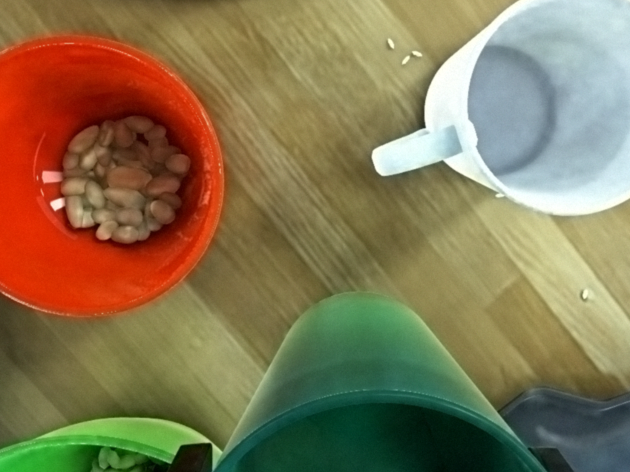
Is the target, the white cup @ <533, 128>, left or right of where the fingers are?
Right

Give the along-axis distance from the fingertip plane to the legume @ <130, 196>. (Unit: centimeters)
11.0 centimeters

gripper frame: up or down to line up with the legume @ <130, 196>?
Up

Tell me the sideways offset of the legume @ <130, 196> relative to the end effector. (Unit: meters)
Left: 0.105 meters

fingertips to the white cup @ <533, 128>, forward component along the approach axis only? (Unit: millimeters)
121 millimeters

